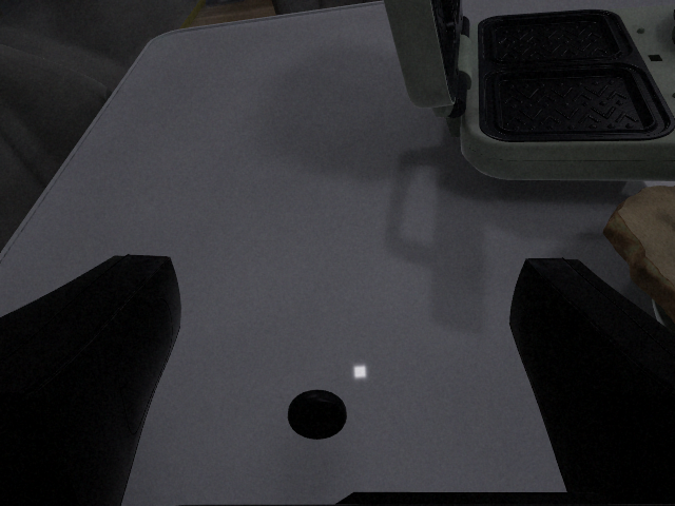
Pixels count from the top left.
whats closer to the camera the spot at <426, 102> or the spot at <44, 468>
spot at <44, 468>
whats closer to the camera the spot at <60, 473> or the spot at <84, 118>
spot at <60, 473>
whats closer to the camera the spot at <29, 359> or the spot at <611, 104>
spot at <29, 359>
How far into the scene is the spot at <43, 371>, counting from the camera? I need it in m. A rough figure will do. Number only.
0.06
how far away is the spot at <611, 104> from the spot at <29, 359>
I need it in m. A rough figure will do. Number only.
0.44
